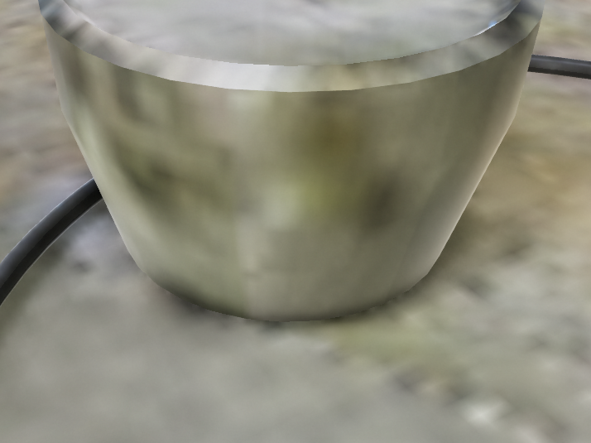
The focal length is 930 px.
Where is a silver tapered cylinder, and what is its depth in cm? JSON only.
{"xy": [380, 70], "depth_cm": 17.9}
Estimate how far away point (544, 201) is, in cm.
26.8
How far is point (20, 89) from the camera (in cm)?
33.2
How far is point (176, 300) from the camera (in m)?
0.233
